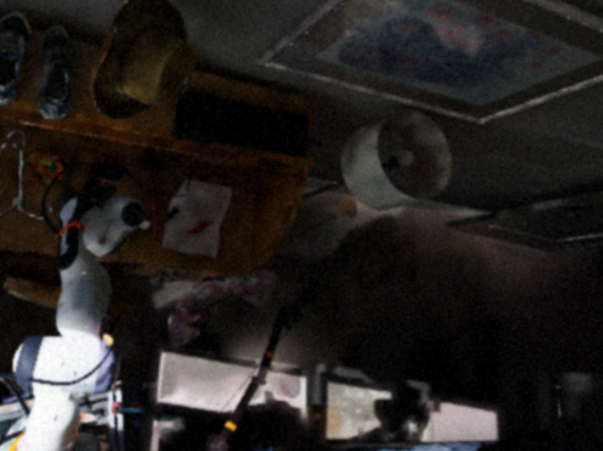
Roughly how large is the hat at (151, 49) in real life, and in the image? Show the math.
Actual size ≈ 31.0 cm
Edges: (117, 119), (174, 5)
Apparent size = sqrt((174 - 117)^2 + (119 - 5)^2) = 127 px
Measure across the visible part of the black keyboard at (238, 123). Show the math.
Actual size ≈ 35.8 cm
Edges: (200, 117), (306, 134)
Apparent size = sqrt((306 - 200)^2 + (134 - 117)^2) = 107 px
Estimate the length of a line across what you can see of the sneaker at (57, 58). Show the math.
Actual size ≈ 26.6 cm
Edges: (55, 120), (59, 24)
Apparent size = sqrt((59 - 55)^2 + (120 - 24)^2) = 96 px
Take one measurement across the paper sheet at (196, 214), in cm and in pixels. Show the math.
Actual size ≈ 26.2 cm
Edges: (187, 253), (204, 181)
Apparent size = sqrt((204 - 187)^2 + (253 - 181)^2) = 74 px
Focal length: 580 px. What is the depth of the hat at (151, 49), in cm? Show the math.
Distance = focal length * actual size / apparent size = 580 * 31.0 / 127 = 141.6 cm
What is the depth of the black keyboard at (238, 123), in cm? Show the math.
Distance = focal length * actual size / apparent size = 580 * 35.8 / 107 = 194.1 cm
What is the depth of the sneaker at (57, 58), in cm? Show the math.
Distance = focal length * actual size / apparent size = 580 * 26.6 / 96 = 160.7 cm
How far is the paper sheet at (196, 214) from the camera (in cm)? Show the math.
Distance = focal length * actual size / apparent size = 580 * 26.2 / 74 = 205.4 cm
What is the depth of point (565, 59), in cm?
165.4
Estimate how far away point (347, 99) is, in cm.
207.7
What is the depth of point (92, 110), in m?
1.630
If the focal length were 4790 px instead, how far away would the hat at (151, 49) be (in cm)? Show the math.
Distance = focal length * actual size / apparent size = 4790 * 31.0 / 127 = 1169.2 cm
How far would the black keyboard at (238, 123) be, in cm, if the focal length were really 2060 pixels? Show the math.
Distance = focal length * actual size / apparent size = 2060 * 35.8 / 107 = 689.2 cm
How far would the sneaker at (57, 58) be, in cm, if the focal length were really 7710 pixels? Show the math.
Distance = focal length * actual size / apparent size = 7710 * 26.6 / 96 = 2136.3 cm
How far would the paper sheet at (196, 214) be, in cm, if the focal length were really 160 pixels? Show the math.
Distance = focal length * actual size / apparent size = 160 * 26.2 / 74 = 56.6 cm
